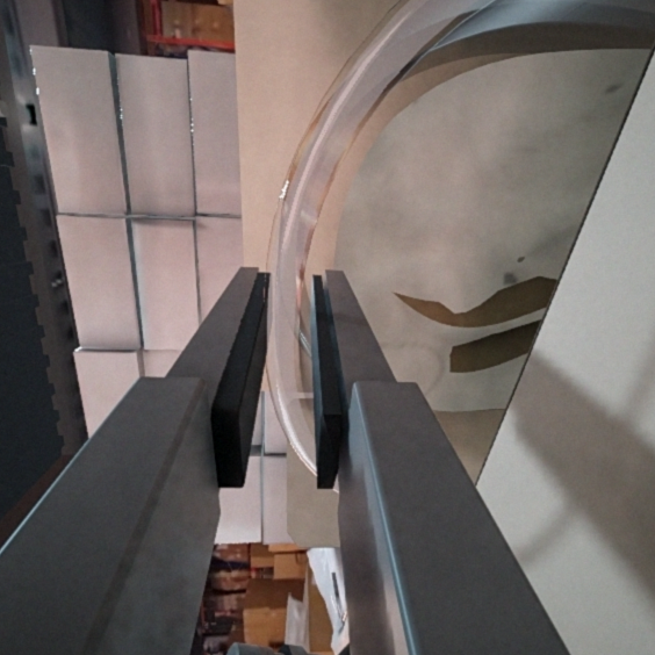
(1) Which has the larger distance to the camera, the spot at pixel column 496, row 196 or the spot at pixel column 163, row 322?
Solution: the spot at pixel column 163, row 322
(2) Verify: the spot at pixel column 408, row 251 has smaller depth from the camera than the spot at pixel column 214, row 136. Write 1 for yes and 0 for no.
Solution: 1
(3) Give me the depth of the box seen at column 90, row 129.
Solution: 30 cm
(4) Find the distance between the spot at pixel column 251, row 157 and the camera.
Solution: 10 cm
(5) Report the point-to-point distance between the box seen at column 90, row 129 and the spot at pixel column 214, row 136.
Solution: 11 cm
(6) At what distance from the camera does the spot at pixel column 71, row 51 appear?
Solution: 28 cm
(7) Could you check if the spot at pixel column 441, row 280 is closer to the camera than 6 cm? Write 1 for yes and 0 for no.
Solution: 0
